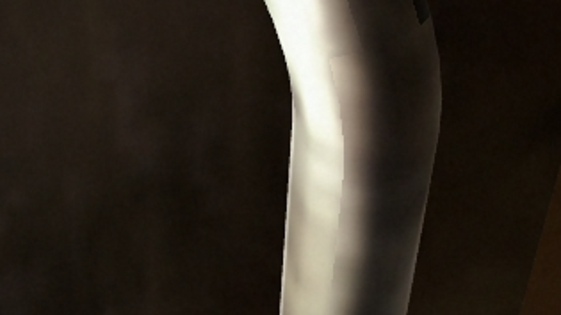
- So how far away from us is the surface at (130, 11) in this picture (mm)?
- 117 mm
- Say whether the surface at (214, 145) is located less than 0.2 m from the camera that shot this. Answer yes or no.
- yes
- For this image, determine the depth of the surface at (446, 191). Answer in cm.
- 16.2 cm
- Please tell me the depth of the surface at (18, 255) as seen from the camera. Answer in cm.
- 12.9 cm
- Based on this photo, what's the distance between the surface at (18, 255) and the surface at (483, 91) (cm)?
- 5.0 cm
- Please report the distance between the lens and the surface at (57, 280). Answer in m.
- 0.135 m
